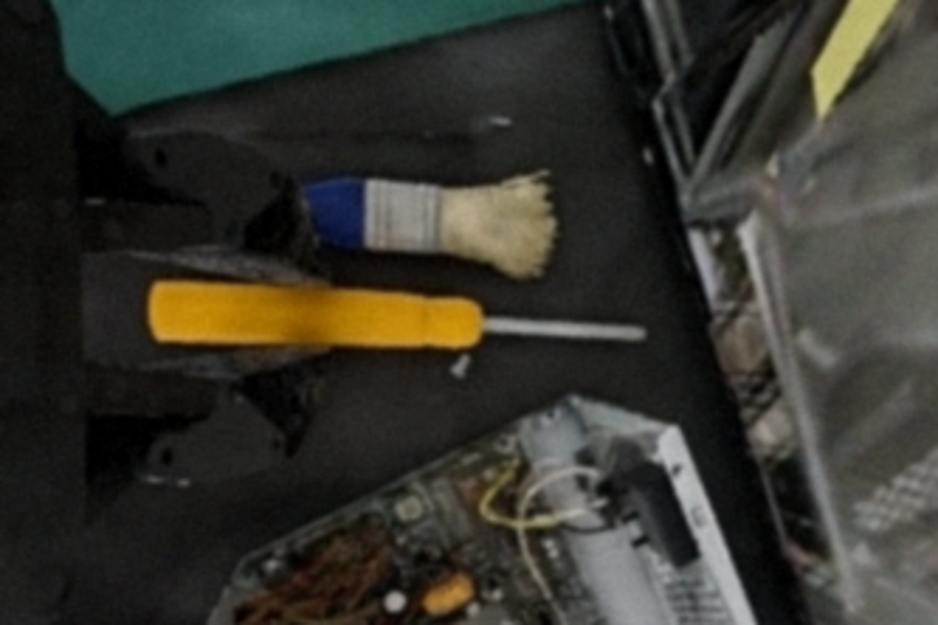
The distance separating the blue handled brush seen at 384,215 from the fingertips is 0.043 metres.
